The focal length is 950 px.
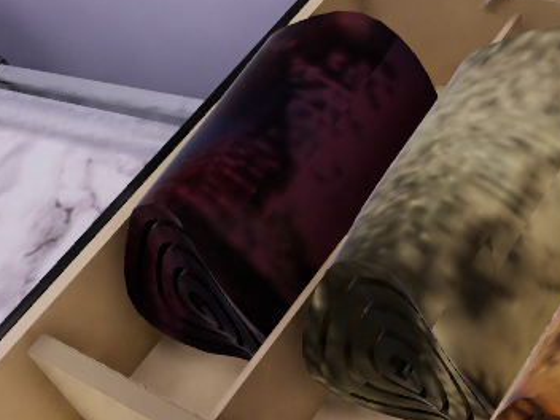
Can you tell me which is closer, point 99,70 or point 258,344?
point 258,344

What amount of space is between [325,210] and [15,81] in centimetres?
25.9

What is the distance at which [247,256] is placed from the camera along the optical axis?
0.753 ft

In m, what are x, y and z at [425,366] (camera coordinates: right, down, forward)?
(0.033, 0.035, 0.211)

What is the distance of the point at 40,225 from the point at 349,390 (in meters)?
0.16

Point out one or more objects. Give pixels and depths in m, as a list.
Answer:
- rolled grey-green tie (544, 175): 0.214 m

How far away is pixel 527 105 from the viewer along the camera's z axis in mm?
221

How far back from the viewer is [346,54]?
0.25 meters

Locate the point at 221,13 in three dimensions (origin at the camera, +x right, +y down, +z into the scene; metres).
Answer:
(-0.023, -0.079, 0.391)

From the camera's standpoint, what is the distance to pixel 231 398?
22.0 cm

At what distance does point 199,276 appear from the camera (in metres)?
0.24

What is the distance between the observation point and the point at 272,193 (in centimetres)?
23.5

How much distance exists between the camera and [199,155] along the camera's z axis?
0.787 ft

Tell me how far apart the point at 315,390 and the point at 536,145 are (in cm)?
8.6

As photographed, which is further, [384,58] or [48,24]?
[48,24]

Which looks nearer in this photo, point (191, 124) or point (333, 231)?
point (333, 231)

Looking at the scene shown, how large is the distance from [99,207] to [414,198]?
16.7 cm

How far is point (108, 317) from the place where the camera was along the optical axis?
0.878 ft
